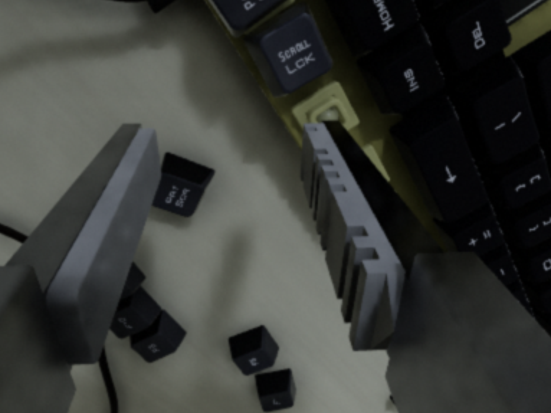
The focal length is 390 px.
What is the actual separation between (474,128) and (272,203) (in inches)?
2.72

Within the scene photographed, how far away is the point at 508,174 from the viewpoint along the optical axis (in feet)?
0.39

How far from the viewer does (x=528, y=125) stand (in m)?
0.11

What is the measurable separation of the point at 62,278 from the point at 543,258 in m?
0.15

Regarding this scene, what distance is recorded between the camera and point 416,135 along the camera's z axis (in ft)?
0.35

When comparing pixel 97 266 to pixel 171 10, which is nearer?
pixel 97 266

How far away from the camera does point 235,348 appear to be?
177 millimetres

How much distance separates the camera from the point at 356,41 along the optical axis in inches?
3.60

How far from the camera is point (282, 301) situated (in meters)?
0.17

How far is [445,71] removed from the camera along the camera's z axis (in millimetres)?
104

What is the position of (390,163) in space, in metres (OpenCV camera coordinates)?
(0.035, -0.014, 0.122)

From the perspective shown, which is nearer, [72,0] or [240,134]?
[72,0]

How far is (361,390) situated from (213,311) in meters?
0.10

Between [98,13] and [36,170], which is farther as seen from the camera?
[36,170]

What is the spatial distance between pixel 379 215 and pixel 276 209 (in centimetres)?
9.7

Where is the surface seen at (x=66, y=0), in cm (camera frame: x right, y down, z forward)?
(-5.8, -5.7, 10.0)

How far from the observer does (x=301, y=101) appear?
10.5 centimetres
